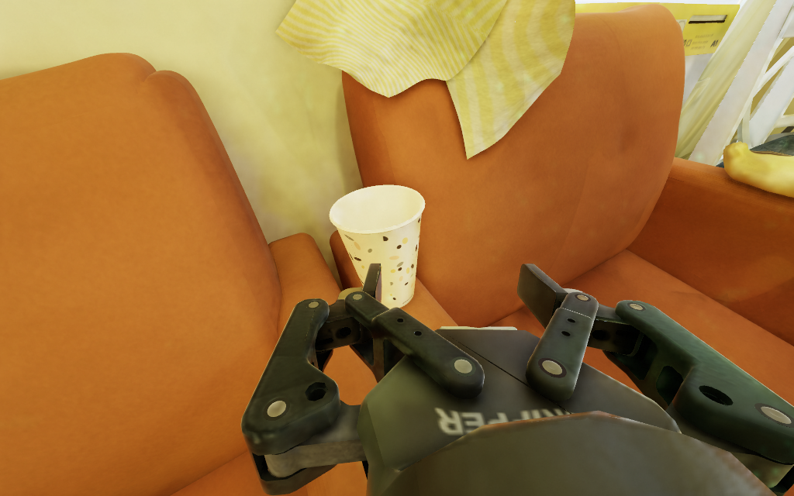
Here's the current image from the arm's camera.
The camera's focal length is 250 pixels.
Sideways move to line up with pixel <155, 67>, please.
28.6 centimeters to the left.
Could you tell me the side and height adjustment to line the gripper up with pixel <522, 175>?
12.9 centimeters to the right; 4.2 centimeters up.
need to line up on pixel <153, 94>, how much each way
23.6 centimeters to the left; 11.7 centimeters up.
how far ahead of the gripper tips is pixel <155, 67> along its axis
~15.1 centimeters.
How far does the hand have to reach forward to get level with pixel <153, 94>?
~8.1 centimeters.
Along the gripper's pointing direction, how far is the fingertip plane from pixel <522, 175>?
~19.6 centimeters.
